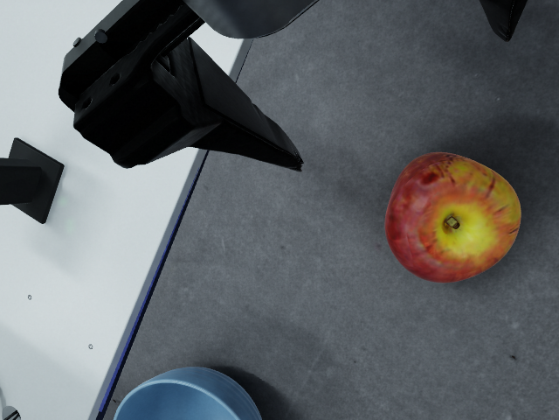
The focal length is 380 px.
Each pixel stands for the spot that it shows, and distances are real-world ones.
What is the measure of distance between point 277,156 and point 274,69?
0.14 m

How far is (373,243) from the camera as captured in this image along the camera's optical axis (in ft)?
0.89

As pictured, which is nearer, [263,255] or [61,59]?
[263,255]

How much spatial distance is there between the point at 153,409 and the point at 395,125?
11.40 inches

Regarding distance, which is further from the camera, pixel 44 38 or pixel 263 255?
pixel 44 38

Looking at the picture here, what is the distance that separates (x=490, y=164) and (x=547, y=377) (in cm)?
14.1

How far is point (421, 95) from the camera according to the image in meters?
0.25

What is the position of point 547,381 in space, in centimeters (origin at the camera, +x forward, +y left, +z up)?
(25.1, -17.1, -11.0)

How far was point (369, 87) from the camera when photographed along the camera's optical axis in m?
0.26

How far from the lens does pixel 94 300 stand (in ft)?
1.11

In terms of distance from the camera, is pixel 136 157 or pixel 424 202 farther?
pixel 424 202

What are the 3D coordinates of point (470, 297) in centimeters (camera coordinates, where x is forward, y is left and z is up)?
(25.7, -12.6, -5.8)

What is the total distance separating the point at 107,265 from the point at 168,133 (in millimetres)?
260

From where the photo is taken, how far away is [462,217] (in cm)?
20.3

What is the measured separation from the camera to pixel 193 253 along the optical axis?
12.21 inches

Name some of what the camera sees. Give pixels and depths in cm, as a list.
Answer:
- apple (438, 200): 19.7 cm

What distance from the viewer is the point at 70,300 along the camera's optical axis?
345 mm

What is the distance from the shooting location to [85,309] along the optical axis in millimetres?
341
